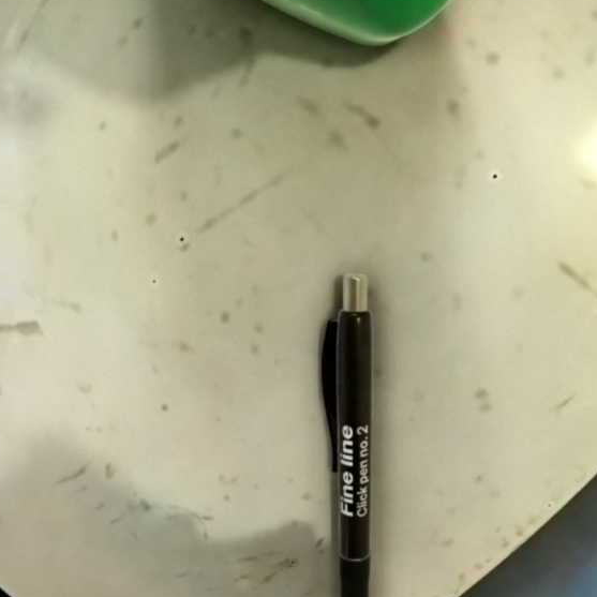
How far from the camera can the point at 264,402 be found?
17.1 centimetres

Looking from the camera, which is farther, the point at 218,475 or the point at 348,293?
the point at 218,475

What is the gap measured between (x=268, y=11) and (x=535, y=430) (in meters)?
0.161

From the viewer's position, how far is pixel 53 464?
189mm

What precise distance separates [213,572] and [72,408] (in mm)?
83

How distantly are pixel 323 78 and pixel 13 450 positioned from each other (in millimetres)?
183

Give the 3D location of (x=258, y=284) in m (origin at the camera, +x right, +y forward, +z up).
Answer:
(-0.012, 0.165, 0.004)

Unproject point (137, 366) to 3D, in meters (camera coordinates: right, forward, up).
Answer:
(-0.056, 0.176, -0.023)

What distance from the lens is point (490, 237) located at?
15.1 cm

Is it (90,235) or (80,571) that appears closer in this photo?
(90,235)

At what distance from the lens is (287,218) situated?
6.29 inches

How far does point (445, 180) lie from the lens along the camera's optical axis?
0.150 meters

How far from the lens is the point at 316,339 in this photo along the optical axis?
165 millimetres

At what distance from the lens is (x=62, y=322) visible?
0.584 ft

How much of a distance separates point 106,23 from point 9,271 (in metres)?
0.095

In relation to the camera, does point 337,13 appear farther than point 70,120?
No

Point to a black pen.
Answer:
[354, 415]

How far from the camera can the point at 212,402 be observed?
17.4 centimetres
